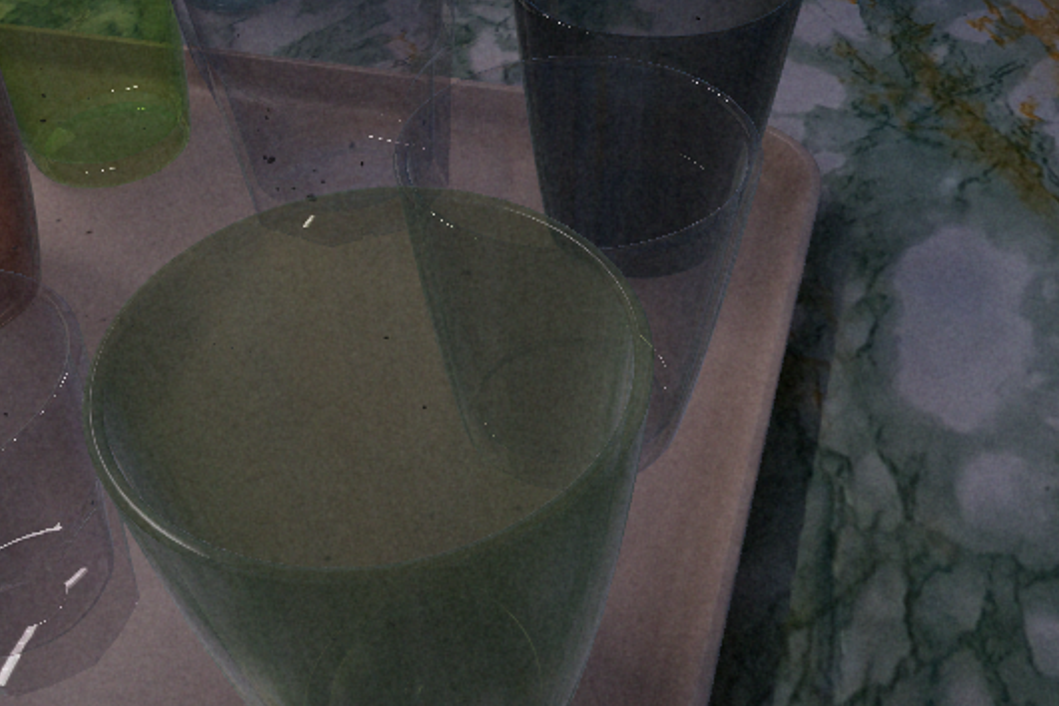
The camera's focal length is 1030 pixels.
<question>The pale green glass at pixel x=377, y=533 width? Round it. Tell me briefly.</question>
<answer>About 7 cm, judging by the image.</answer>
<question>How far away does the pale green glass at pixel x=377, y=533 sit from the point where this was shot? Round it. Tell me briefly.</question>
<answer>Close to 22 cm.</answer>
